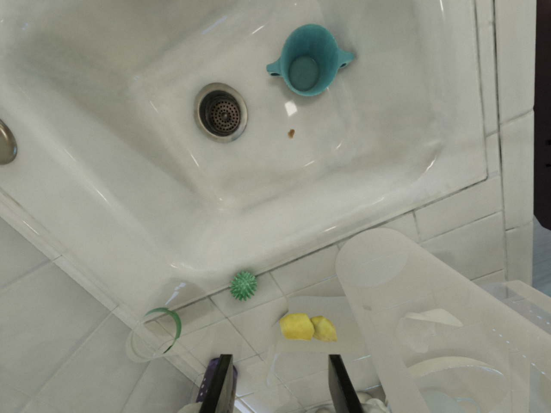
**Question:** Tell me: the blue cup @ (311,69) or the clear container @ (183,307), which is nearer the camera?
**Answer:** the clear container

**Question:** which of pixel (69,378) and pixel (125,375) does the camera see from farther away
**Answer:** pixel (125,375)

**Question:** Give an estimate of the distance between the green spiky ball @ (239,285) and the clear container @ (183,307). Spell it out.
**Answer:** five inches

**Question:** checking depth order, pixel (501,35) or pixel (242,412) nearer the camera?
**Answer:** pixel (501,35)

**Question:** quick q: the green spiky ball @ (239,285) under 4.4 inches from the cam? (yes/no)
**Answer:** no

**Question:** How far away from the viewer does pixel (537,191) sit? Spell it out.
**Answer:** fifteen inches

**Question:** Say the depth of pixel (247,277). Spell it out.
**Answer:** ten inches

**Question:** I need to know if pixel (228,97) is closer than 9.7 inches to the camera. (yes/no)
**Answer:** no

